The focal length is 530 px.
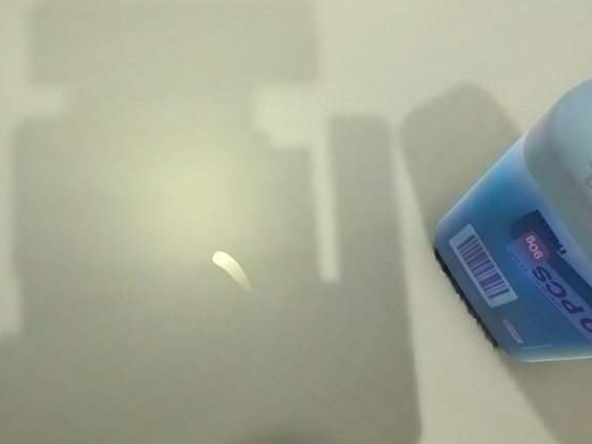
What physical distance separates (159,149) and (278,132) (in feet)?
0.15

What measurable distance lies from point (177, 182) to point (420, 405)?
0.12 meters

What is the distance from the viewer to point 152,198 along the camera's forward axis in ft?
0.66

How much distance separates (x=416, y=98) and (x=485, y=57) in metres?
0.03

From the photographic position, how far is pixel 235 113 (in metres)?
0.21

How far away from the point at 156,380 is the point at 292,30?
0.14 m

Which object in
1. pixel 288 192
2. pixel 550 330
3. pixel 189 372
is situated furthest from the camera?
pixel 288 192

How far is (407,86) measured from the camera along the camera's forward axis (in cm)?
21.8

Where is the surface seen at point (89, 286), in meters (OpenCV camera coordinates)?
(-0.075, 0.024, 0.190)

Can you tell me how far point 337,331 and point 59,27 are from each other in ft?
0.53

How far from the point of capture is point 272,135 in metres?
0.21

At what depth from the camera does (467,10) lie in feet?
0.75

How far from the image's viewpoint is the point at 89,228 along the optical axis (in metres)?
0.20

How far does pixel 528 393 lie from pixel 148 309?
13.7 centimetres

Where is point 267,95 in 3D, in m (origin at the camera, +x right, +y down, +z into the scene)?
(-0.011, -0.048, 0.215)

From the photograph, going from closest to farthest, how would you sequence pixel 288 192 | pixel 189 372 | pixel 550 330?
pixel 550 330, pixel 189 372, pixel 288 192

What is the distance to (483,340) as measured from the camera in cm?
18.9

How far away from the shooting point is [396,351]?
7.35 inches

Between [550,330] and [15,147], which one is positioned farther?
[15,147]

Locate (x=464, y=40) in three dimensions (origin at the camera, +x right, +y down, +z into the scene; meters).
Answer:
(0.066, -0.071, 0.225)

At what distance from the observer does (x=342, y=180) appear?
0.674 feet

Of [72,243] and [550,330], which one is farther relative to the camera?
[72,243]

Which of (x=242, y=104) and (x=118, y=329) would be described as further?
(x=242, y=104)
